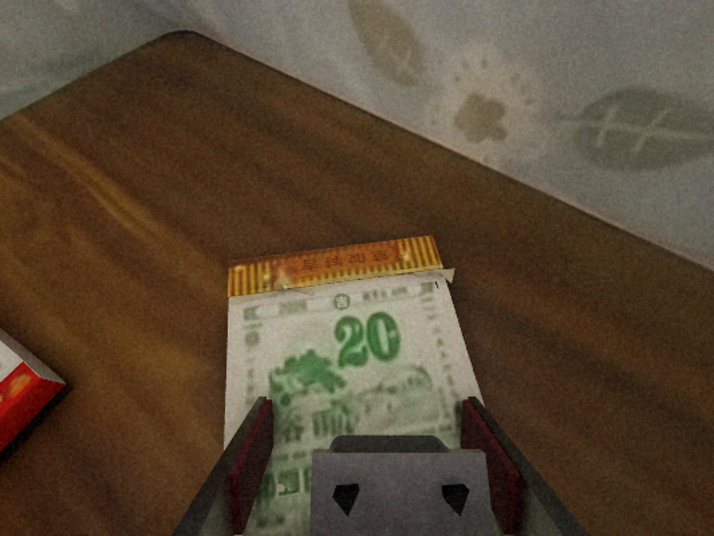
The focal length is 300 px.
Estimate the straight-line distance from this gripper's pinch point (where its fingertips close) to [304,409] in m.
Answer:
0.03

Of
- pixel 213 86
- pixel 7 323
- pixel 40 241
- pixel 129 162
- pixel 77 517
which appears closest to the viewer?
pixel 77 517

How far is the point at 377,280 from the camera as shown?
17.7 centimetres

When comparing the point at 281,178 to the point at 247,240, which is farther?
the point at 281,178

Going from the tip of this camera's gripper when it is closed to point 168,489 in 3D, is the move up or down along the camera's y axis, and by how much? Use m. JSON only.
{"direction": "down", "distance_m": 0.037}

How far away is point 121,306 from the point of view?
0.19 meters

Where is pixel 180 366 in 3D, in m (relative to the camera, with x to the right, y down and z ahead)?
(-0.102, 0.057, 0.171)

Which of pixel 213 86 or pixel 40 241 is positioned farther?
pixel 213 86

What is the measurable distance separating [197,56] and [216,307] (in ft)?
0.95

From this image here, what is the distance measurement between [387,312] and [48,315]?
0.689 feet

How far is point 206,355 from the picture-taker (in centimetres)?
17.4

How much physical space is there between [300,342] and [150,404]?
3.53 inches

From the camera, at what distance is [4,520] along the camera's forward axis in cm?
13.8

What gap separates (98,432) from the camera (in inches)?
6.12

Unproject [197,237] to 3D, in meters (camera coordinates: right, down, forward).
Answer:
(-0.113, -0.021, 0.212)

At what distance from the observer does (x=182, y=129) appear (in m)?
0.26

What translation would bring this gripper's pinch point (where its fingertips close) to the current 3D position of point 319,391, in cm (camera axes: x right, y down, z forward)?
(-2.3, -0.9, 1.1)

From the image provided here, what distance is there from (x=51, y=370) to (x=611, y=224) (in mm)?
372

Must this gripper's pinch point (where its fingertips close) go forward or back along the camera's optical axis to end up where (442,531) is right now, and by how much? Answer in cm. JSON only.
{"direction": "back", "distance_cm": 9.4}

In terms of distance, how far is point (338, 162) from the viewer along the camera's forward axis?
9.74 inches

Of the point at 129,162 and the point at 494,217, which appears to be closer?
the point at 494,217

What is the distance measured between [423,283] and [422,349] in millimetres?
38

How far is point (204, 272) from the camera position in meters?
0.20

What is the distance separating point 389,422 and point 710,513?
158 mm

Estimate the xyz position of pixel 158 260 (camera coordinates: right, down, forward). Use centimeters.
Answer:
(-13.5, -0.5, 20.3)

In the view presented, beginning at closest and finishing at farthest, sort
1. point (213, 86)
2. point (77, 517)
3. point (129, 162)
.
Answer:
point (77, 517) < point (129, 162) < point (213, 86)

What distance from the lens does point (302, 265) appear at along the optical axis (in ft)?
0.59
